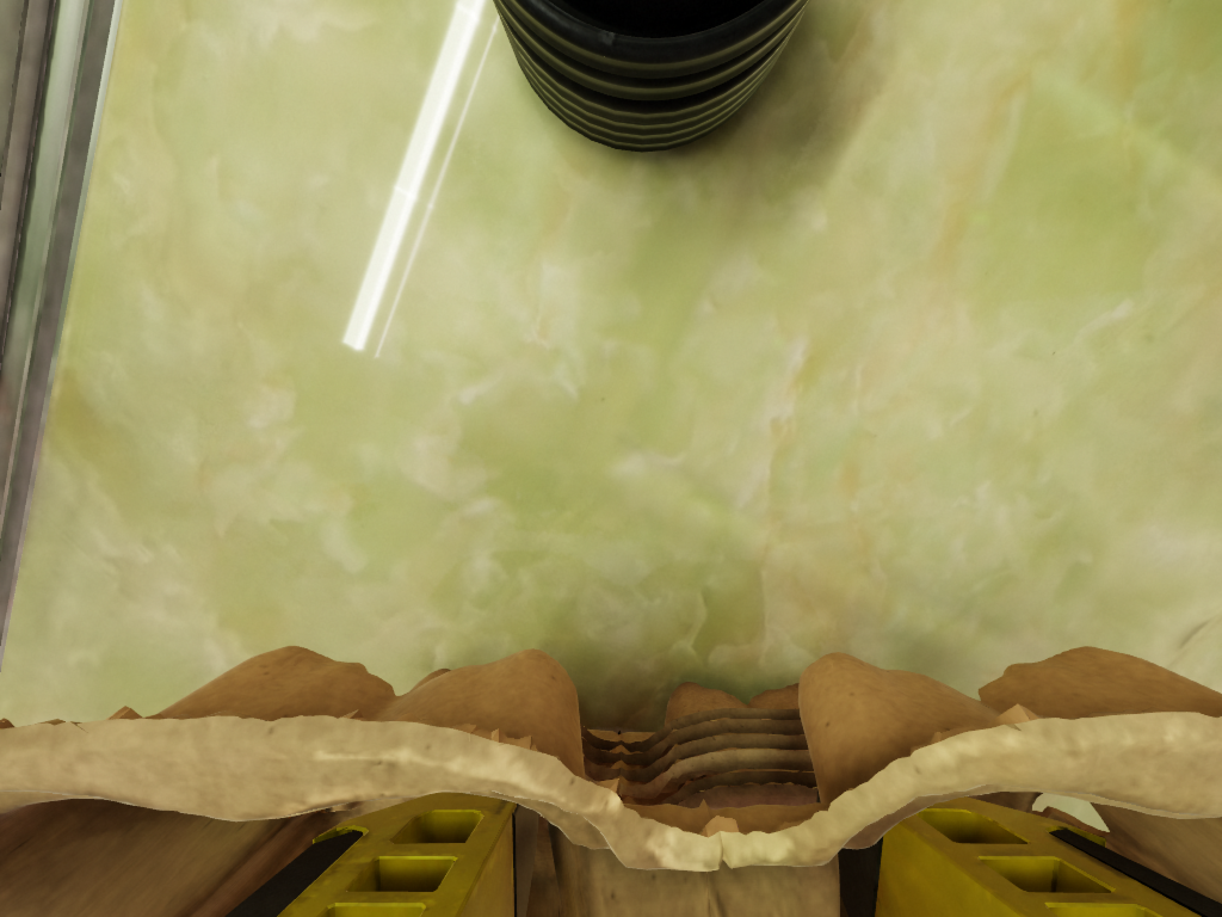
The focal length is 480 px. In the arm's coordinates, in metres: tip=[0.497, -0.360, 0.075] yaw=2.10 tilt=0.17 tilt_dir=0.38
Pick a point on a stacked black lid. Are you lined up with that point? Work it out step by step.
Stacked black lid: at (649, 129)
Where the gripper would land: (650, 553)
Error right in the picture: about -0.004 m
Error up in the picture: about 0.145 m
Picture right, in the arm's axes = (cos(yaw), sin(yaw)) = (cos(2.10), sin(2.10)) = (-0.505, 0.863)
Picture up, in the arm's axes = (-sin(yaw), cos(yaw)) = (-0.863, -0.505)
Move = error right * picture right + error up * picture up = -0.004 * (-0.505, 0.863) + 0.145 * (-0.863, -0.505) = (-0.123, -0.077) m
Target = tip + move = (0.497, -0.360) + (-0.123, -0.077) = (0.374, -0.437) m
Length of the move = sqrt((-0.123)^2 + (-0.077)^2) = 0.145 m
Lined up (within 0.02 m)? 0.145 >= 0.02, so no
